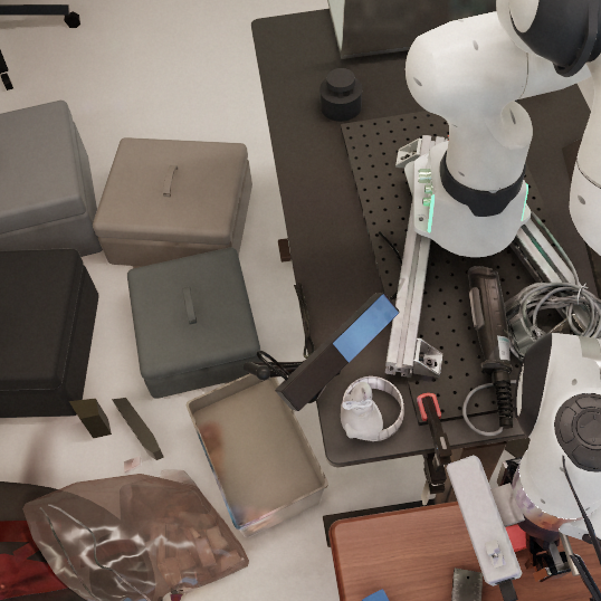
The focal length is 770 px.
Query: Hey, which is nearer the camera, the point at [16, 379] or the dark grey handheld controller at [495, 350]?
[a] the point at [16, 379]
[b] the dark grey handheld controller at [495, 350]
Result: b
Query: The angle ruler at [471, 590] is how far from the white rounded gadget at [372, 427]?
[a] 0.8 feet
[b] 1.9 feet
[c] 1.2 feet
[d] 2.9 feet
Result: a
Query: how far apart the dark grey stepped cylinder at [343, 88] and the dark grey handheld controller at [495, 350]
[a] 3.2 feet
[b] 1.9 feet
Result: b
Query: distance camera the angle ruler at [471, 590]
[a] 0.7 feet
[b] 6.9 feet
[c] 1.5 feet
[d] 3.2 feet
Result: d
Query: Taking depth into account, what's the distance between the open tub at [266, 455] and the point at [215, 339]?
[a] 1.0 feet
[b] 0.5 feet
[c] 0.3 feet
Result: a
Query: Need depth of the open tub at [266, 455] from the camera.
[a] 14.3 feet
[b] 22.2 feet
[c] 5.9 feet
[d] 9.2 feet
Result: c
